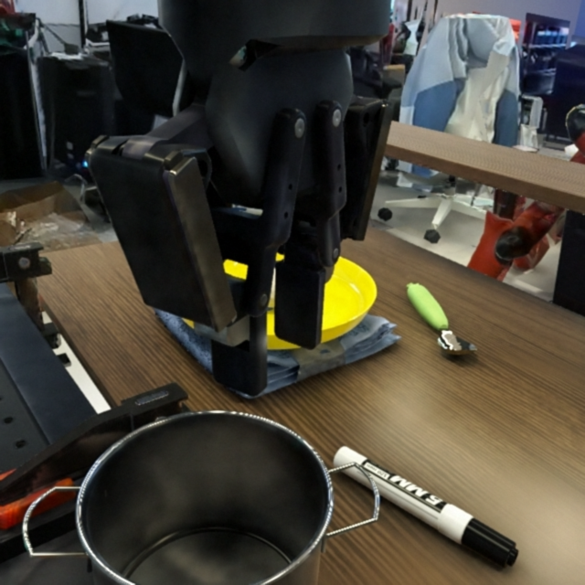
Tell me: the metal pot at 217,512 or the green handled spoon at 423,307, which is nearer the camera?
the metal pot

Tell me: the spot at 497,545 or the spot at 402,431, which is nearer the camera?
the spot at 497,545

Tell me: the spot at 501,526 or the spot at 78,249, which is nearer the camera?
the spot at 501,526

Tell me: the spot at 66,422 or the spot at 271,207, which is nearer the camera?
the spot at 271,207

How far does the camera sit from the spot at 294,321 in centimeters? Spell it out.
twenty-six centimetres

How long would a straight line from the metal pot at 217,512 to the spot at 66,422 be in centimeters? Spell it out.
thirteen centimetres

Could you work out the distance between the spot at 402,431 and the spot at 271,207 in centimeters? Spell it out.
twenty-eight centimetres

